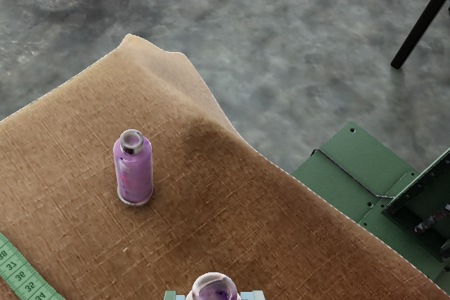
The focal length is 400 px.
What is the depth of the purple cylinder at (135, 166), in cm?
25.9
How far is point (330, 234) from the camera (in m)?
0.29
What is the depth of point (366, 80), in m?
1.33
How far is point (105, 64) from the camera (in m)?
0.35
